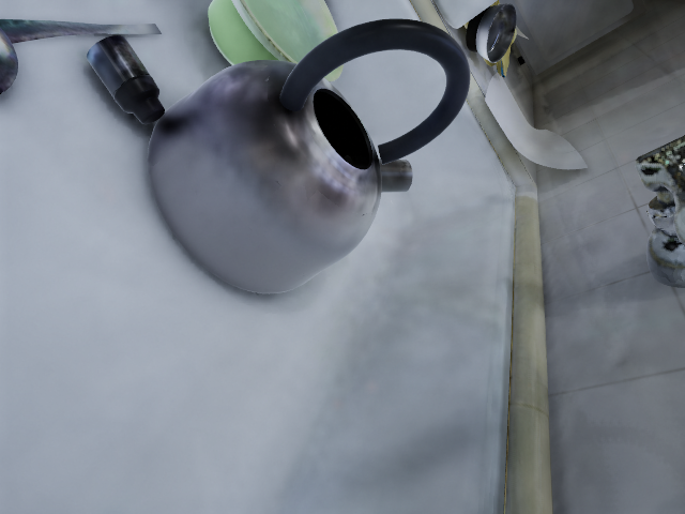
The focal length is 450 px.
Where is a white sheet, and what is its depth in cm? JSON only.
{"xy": [498, 92], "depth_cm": 66.6}
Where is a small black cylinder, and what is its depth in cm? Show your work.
Location: (119, 76)
Edges: (110, 92), (145, 68)
Size in the image = √((145 - 110)² + (92 - 68)²) = 42 px
Real size ≈ 3.2 cm
Depth = focal length × real size / size in the image = 450 × 3.2 / 42 = 34.3 cm
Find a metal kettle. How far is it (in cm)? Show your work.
Location: (284, 189)
Edges: (177, 239), (454, 38)
Size in the image = √((454 - 177)² + (239 - 38)²) = 342 px
Real size ≈ 23.7 cm
Depth = focal length × real size / size in the image = 450 × 23.7 / 342 = 31.2 cm
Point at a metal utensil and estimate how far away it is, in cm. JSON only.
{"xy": [21, 28], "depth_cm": 31.1}
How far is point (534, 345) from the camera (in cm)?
36.1
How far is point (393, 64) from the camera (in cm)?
57.4
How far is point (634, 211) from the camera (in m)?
0.447
